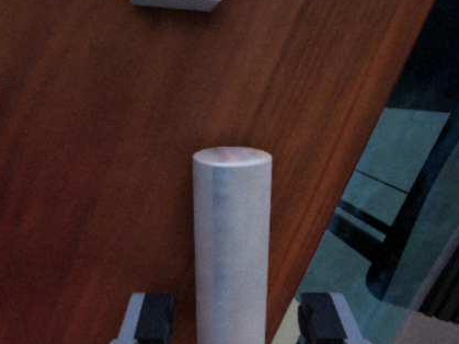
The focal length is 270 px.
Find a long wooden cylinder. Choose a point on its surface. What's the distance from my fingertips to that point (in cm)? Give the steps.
Where the fingertips would meet: at (236, 298), depth ≈ 10.5 cm
Long wooden cylinder: at (234, 229), depth ≈ 9.2 cm
Forward = object depth - fingertip depth = 9.2 - 10.5 = -1.3 cm
Right of the fingertips ≈ -0.1 cm
Down from the fingertips ≈ -3.2 cm
Total distance = √(forward² + right² + down²) = √((-1.3)² + (-0.1)² + (-3.2)²) = 3.5 cm
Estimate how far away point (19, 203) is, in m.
0.097
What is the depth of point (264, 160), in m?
0.094
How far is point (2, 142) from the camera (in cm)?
9.2
